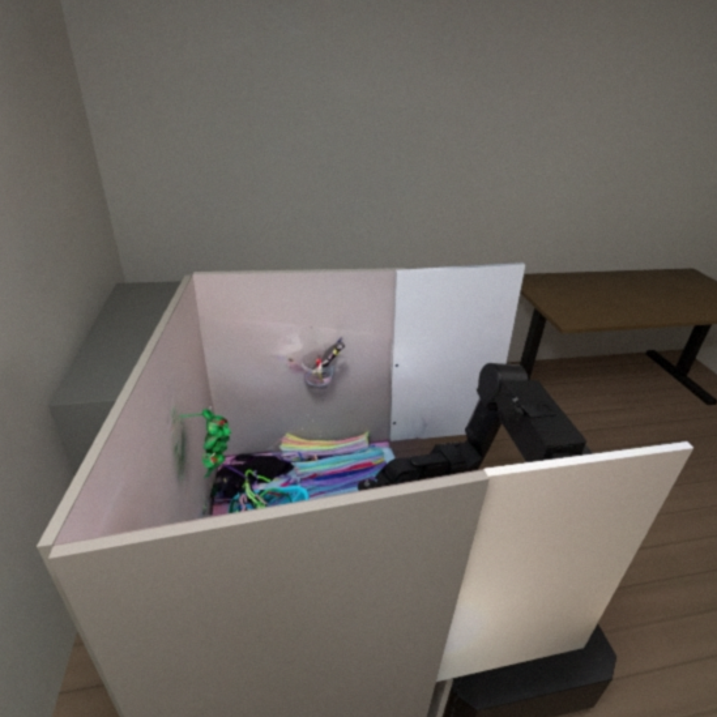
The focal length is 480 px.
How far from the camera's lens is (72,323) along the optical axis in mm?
2021

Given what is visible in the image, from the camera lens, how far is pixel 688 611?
2080 millimetres

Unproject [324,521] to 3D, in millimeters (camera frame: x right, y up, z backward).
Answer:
(-48, -236, -716)

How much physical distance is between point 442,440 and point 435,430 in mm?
1162

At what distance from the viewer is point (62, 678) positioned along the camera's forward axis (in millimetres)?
1813

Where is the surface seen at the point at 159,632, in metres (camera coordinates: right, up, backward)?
(-0.301, -0.416, -0.768)

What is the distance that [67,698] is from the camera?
1775 mm

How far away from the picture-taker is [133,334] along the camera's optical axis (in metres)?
2.147

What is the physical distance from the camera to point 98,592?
2.240 feet

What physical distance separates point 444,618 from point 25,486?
139.4 cm

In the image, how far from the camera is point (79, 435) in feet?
6.050

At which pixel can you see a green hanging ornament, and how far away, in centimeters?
(216,427), 116.9 centimeters

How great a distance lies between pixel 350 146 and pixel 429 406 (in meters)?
1.590

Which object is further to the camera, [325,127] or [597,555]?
[325,127]

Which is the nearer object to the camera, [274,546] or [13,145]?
[274,546]

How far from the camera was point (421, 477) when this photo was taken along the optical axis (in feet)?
5.052

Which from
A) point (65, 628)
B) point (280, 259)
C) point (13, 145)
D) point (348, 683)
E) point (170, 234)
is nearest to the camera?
point (348, 683)

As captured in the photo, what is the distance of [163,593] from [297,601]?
8.30 inches
